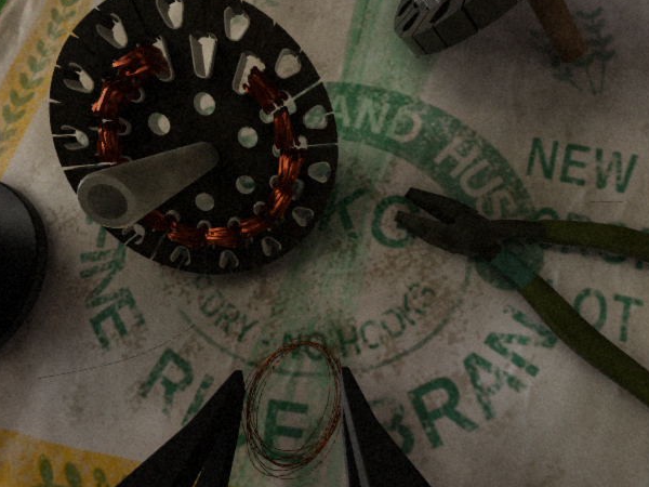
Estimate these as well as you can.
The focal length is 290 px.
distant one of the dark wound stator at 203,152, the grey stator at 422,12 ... the grey stator
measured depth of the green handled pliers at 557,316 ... 14.6cm
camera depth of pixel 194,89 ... 11.9cm
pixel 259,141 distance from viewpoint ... 13.1cm
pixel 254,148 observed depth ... 13.2cm
